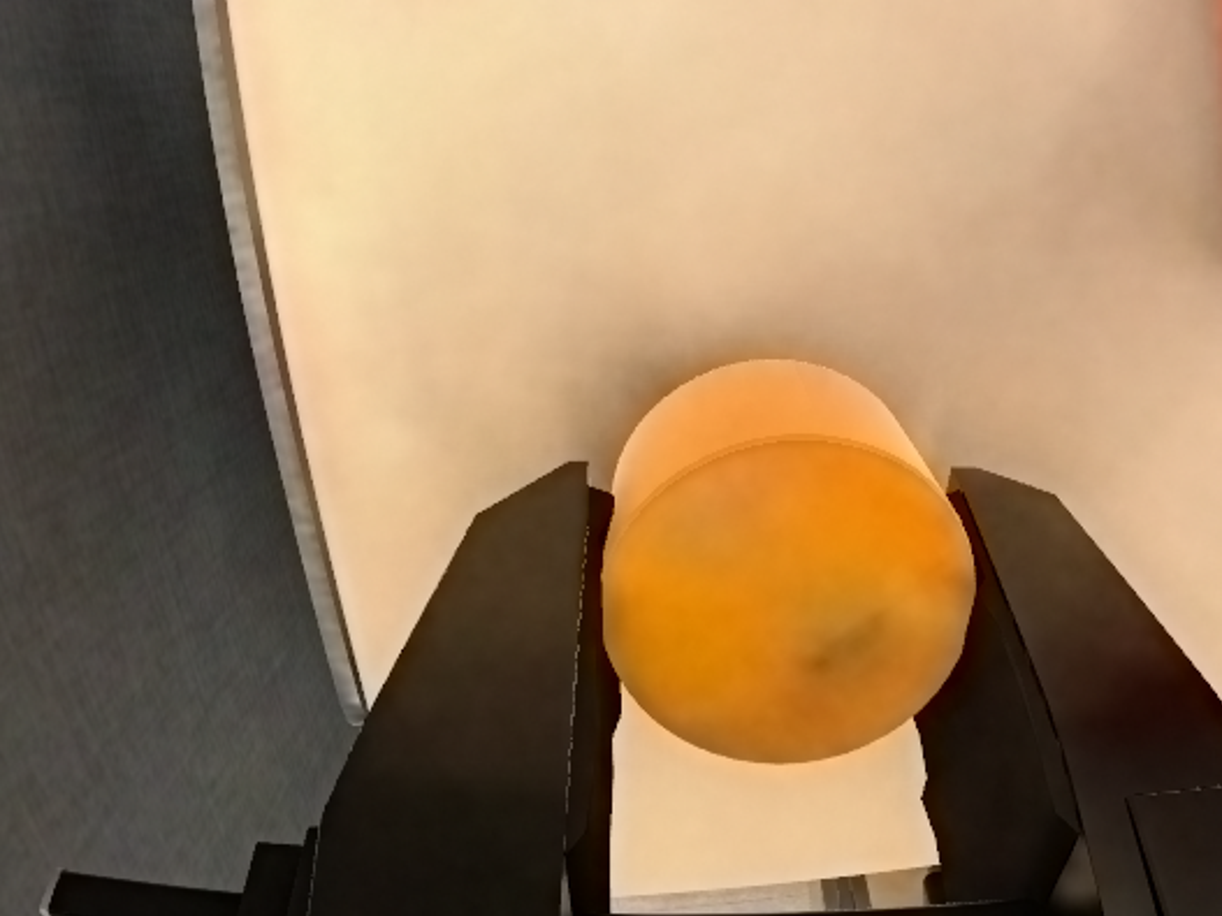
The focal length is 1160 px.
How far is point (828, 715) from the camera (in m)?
0.083
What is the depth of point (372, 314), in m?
0.112
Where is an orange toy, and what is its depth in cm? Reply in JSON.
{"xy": [835, 562], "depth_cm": 8.0}
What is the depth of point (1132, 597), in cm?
7.7
